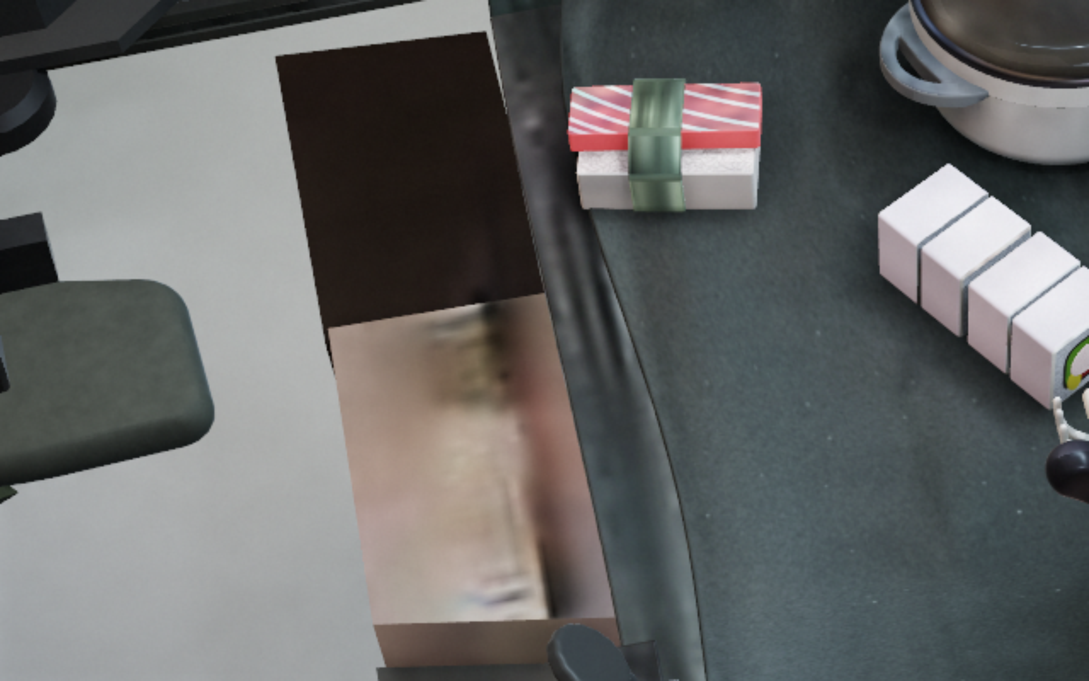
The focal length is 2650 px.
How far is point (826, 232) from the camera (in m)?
1.04
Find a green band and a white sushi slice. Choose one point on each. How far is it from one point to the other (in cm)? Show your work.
Green band: pixel (645, 183), depth: about 103.6 cm
White sushi slice: pixel (1030, 278), depth: about 96.4 cm
Difference in the image plane: about 14.2 cm
Depth difference = 103.6 - 96.4 = 7.2 cm
Straight-line distance = sqrt(difference in the image plane^2 + depth difference^2) = sqrt(14.2^2 + 7.2^2) = 15.9 cm
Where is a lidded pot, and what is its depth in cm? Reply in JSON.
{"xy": [1031, 109], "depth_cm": 100.5}
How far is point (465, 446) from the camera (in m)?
1.37
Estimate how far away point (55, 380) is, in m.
1.09
